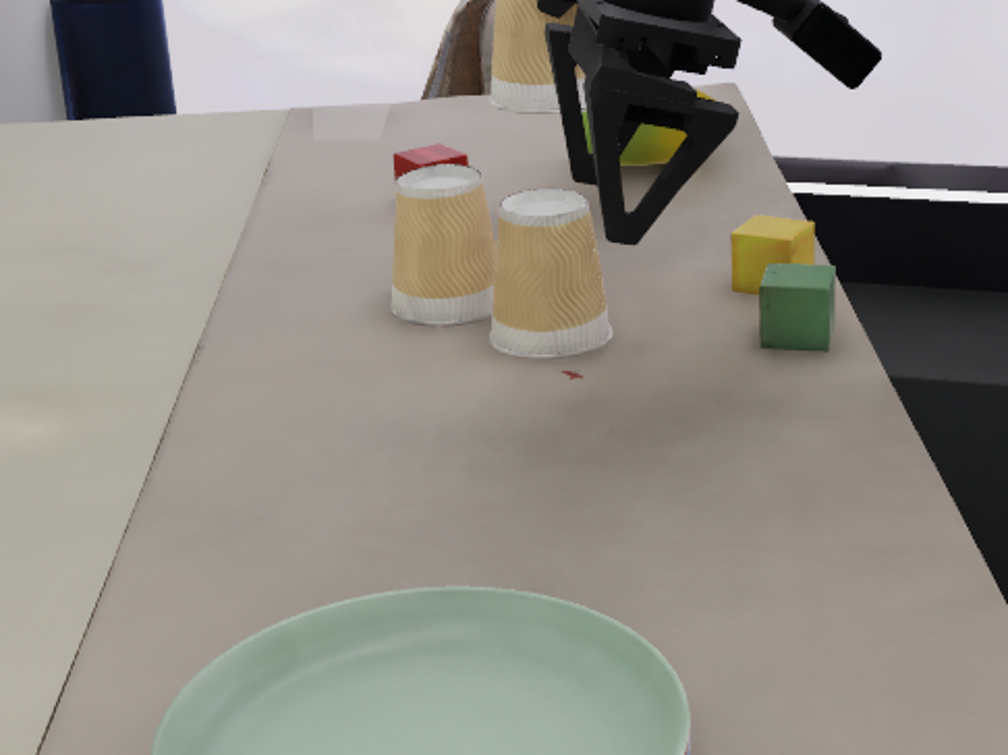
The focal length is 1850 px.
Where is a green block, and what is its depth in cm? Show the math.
Location: (801, 301)
Edges: (797, 263), (797, 350)
Size in pixels = 350 − 263 = 87 px
Actual size ≈ 5.2 cm
Distance = focal length × actual size / size in pixels = 1850 × 5.2 / 87 = 110.6 cm
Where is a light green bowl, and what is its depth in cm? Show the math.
Location: (291, 720)
Edges: (156, 732), (688, 732)
Size in pixels = 688 − 156 = 532 px
Actual size ≈ 19.0 cm
Distance = focal length × actual size / size in pixels = 1850 × 19.0 / 532 = 66.1 cm
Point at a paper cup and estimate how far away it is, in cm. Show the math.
Location: (430, 200)
Edges: (440, 327), (448, 164)
Size in pixels = √((448 − 440)² + (327 − 164)²) = 163 px
Actual size ≈ 10.3 cm
Distance = focal length × actual size / size in pixels = 1850 × 10.3 / 163 = 116.9 cm
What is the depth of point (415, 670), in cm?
72.1
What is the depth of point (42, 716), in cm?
73.1
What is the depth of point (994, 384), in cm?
212.4
